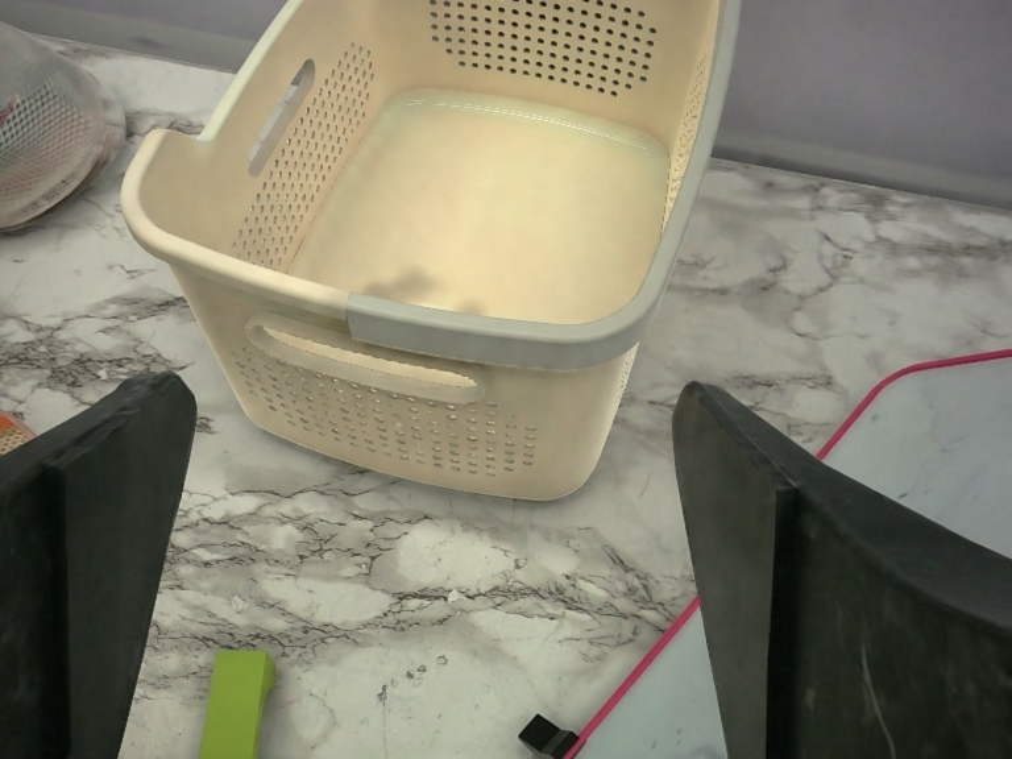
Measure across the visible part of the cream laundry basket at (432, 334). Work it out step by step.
Actual span ~ 26.5 cm
Opposite edges: (147, 133), (674, 264)
Apparent span = sqrt((674 - 147)**2 + (264 - 133)**2) = 543 px
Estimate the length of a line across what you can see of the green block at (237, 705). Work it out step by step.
Actual span ~ 2.8 cm
Opposite edges: (208, 700), (261, 710)
Apparent span = sqrt((261 - 208)**2 + (710 - 700)**2) = 54 px
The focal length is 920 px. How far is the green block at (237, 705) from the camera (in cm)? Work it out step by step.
Distance = focal length * actual span / apparent span = 920 * 2.8 / 54 = 47.7 cm
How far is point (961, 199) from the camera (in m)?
0.754
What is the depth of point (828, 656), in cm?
9.6
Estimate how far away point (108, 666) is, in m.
0.121
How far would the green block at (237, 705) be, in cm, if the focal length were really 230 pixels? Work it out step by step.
Distance = focal length * actual span / apparent span = 230 * 2.8 / 54 = 11.9 cm
